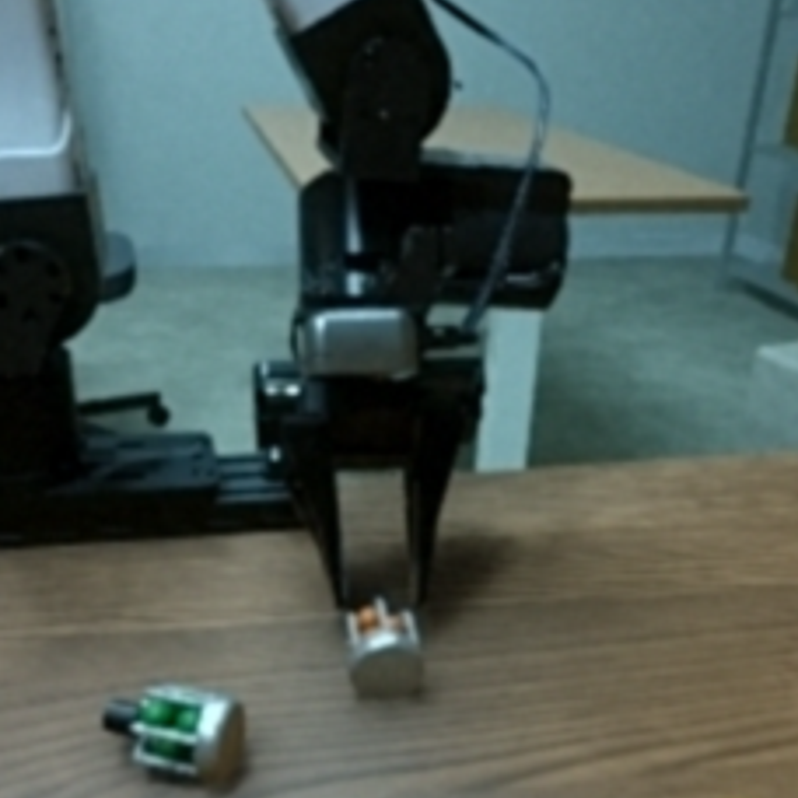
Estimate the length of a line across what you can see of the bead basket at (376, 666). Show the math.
Actual span ≈ 2.8 cm
Opposite edges: (347, 651), (419, 651)
Span in the image = 419 - 347 = 72 px
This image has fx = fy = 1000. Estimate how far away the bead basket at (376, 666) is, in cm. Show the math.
Distance = focal length · actual span / span in the image = 1000 · 2.8 / 72 = 38.9 cm
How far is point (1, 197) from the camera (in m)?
0.425
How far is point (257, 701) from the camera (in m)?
0.400
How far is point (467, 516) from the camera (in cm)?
54.5
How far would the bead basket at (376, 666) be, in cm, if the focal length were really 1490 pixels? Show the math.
Distance = focal length · actual span / span in the image = 1490 · 2.8 / 72 = 57.9 cm
